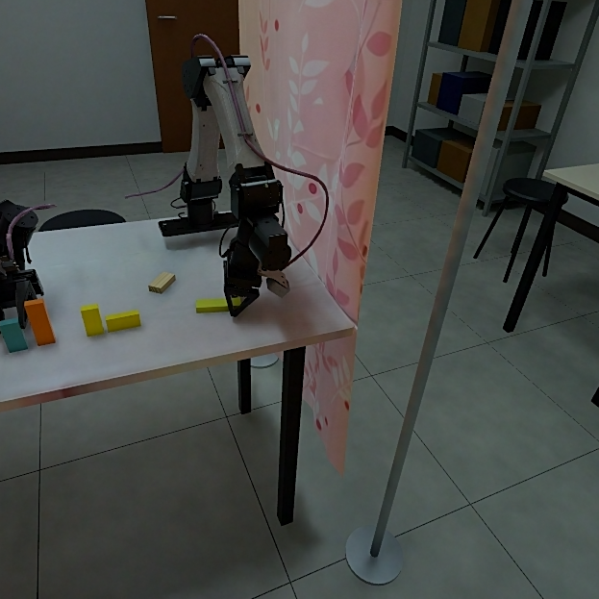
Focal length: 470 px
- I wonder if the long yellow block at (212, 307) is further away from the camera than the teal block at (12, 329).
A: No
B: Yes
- B
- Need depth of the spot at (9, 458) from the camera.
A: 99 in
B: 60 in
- B
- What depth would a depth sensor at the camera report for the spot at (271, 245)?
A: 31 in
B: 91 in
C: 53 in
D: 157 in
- A
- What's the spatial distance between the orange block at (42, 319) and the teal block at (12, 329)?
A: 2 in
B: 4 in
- A
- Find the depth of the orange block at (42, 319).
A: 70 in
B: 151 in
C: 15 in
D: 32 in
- D
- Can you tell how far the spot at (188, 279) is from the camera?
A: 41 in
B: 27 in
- A
